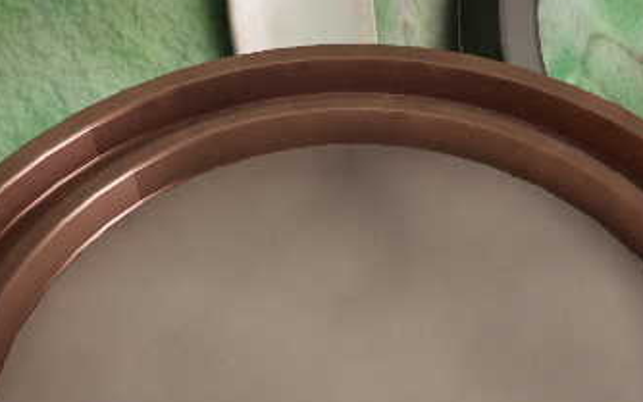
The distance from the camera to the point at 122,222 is 0.083 m.
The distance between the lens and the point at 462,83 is 0.090 m.
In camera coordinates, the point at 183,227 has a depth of 0.082 m.
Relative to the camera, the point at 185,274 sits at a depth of 0.079 m.
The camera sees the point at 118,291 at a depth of 0.078 m.
